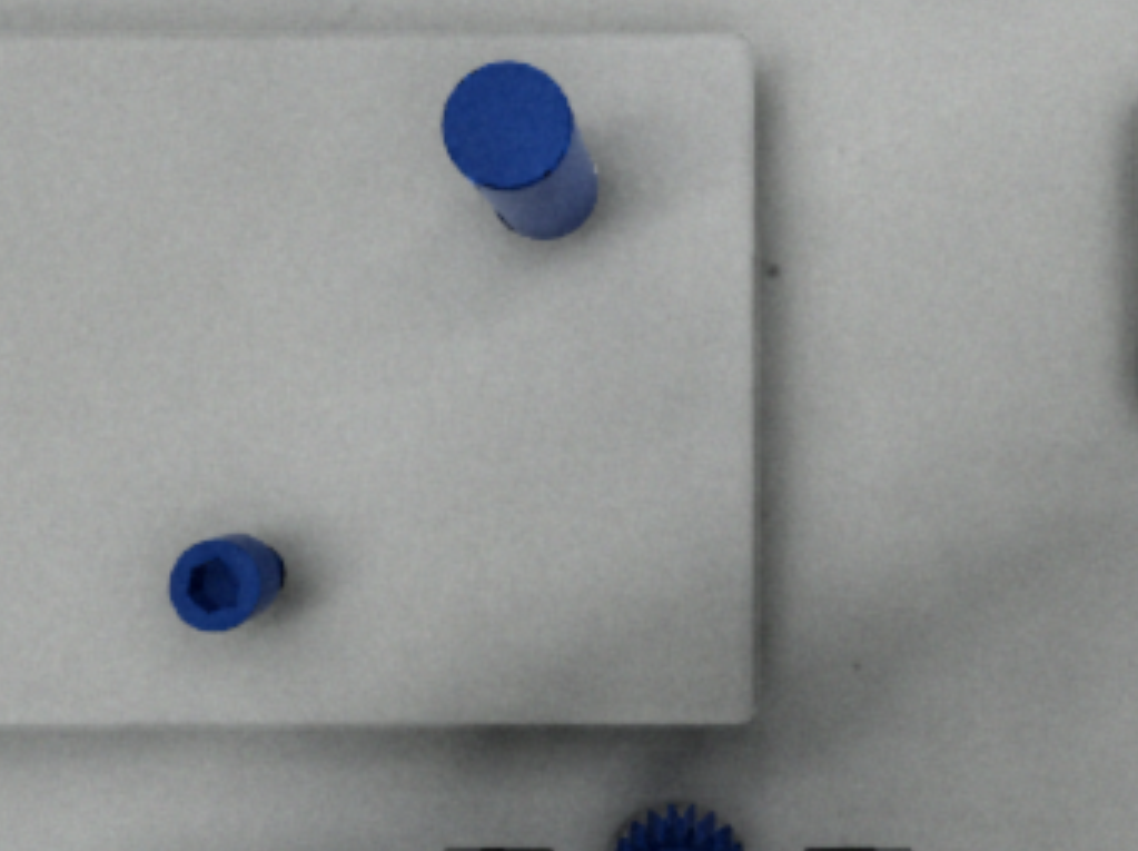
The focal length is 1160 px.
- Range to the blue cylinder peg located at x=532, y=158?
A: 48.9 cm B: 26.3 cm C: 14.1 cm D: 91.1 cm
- C
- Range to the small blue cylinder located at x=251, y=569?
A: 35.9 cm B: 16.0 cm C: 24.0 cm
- B
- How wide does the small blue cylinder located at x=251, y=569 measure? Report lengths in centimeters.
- 1.3 cm
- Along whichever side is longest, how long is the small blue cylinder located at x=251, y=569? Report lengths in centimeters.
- 1.8 cm
